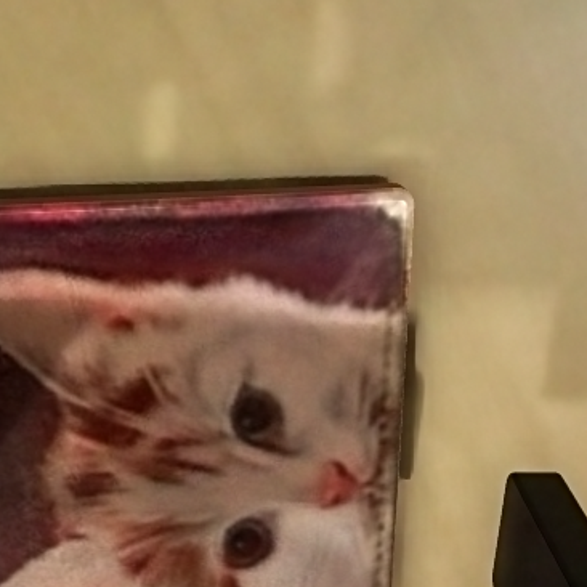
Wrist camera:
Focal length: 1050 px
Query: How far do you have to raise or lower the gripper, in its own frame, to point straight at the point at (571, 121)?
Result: Up by 5.6 centimetres
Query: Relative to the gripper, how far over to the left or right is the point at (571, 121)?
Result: Right by 5.4 centimetres
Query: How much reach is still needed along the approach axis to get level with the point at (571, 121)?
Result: 1.1 centimetres
